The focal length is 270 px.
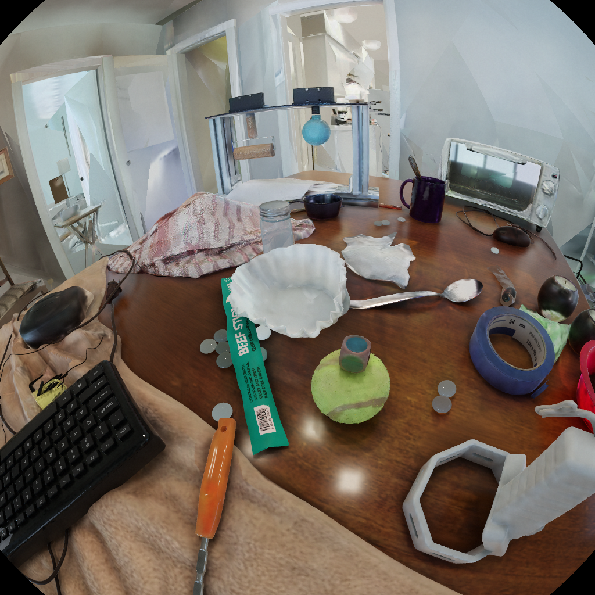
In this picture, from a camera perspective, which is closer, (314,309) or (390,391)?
(390,391)

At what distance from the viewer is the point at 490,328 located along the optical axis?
26.1 centimetres

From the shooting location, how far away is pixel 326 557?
0.391ft

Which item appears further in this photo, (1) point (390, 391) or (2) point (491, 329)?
(2) point (491, 329)

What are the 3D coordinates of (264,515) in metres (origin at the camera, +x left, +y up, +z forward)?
(0.024, -0.153, 0.145)

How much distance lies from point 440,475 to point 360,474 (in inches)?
2.64

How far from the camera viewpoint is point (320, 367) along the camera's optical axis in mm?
202

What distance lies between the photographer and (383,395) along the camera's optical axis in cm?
18.4

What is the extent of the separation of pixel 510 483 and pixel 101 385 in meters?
0.330

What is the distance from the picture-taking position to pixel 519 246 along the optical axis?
18.09 inches

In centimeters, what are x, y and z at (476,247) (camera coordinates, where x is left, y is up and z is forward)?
(-36.5, 10.3, 46.0)

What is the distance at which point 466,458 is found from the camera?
164 millimetres

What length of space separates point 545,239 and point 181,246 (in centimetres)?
89.3

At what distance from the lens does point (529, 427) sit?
17.0 centimetres

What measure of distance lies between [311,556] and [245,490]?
69 mm

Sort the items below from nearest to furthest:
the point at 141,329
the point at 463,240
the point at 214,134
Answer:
the point at 141,329, the point at 463,240, the point at 214,134

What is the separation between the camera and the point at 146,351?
0.293m
